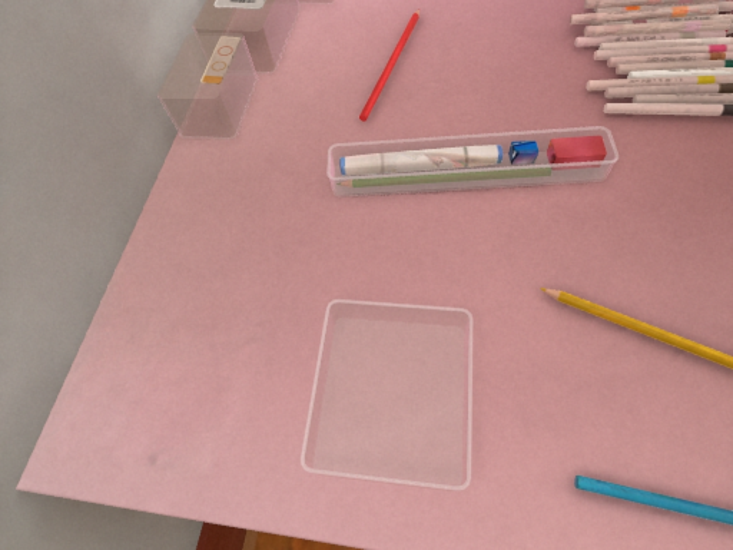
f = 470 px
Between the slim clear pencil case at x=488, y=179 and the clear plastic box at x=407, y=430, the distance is 0.202 m.
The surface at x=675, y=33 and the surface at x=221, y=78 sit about 0.417 m from each other.
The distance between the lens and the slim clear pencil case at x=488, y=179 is 0.369 m.
